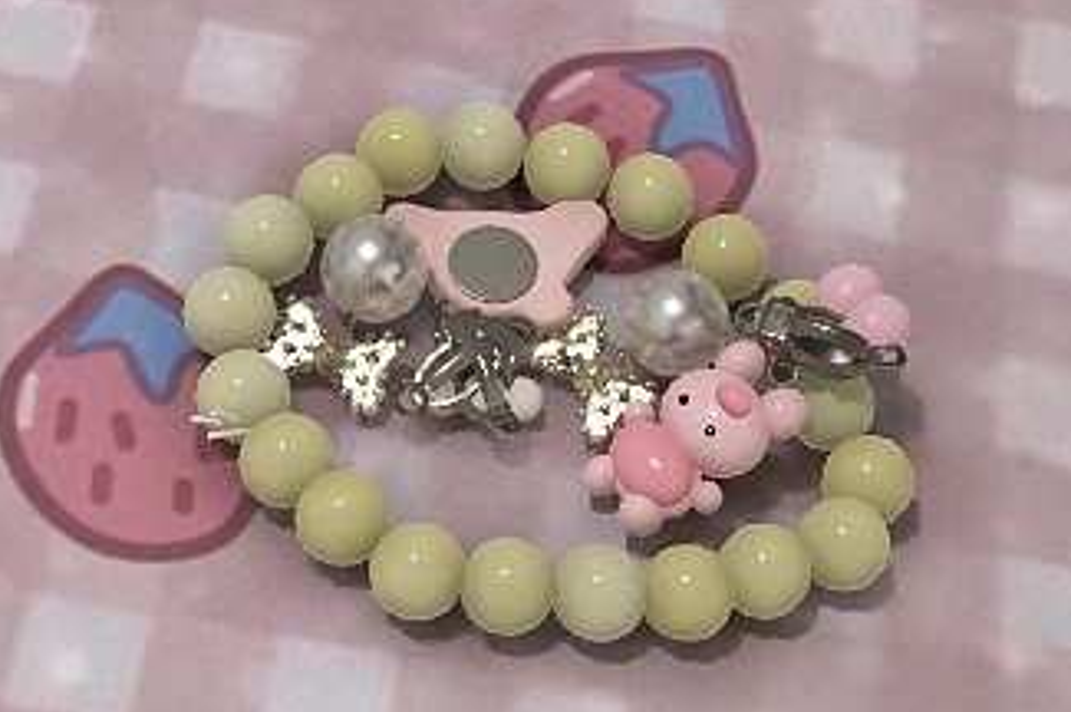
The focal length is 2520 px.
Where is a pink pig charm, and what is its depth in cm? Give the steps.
Pixel: (713, 413)
Edge pixels: (617, 494), (882, 289)
Span in pixels = √((882 − 617)² + (494 − 289)²) = 335 px
Actual span ≈ 3.5 cm
Distance = focal length × actual span ÷ span in pixels = 2520 × 3.5 ÷ 335 = 26.3 cm
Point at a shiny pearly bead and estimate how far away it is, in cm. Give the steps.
Pixel: (680, 301)
Edge pixels: (574, 387), (716, 287)
Span in pixels = √((716 − 574)² + (387 − 287)²) = 174 px
Actual span ≈ 1.9 cm
Distance = focal length × actual span ÷ span in pixels = 2520 × 1.9 ÷ 174 = 27.5 cm
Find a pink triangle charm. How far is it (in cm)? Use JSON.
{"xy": [482, 308], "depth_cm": 27.2}
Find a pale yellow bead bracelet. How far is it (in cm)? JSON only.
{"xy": [752, 585], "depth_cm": 25.4}
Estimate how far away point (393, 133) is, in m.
0.28
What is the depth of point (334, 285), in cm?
26.7
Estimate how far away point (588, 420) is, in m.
0.27
